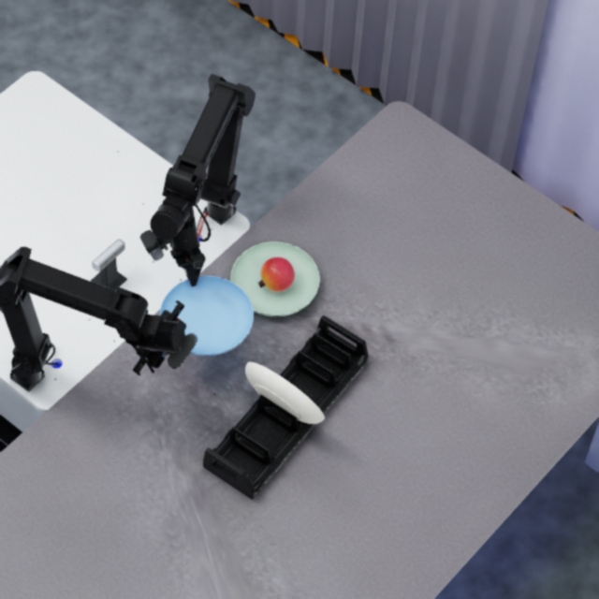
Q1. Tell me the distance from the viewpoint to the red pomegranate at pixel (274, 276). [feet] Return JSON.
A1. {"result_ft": 13.2}

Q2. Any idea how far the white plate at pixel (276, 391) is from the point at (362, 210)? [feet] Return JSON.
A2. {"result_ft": 2.2}

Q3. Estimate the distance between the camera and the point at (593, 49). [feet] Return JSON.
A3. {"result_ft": 15.2}

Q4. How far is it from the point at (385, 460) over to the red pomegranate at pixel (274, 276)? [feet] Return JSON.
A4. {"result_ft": 1.6}

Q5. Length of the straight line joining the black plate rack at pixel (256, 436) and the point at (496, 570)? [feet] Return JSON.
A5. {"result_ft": 3.3}

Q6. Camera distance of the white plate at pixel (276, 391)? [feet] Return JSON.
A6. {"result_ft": 12.3}

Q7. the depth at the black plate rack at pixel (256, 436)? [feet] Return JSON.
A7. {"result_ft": 12.7}

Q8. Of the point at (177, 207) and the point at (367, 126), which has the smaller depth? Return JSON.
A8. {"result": "point at (177, 207)"}

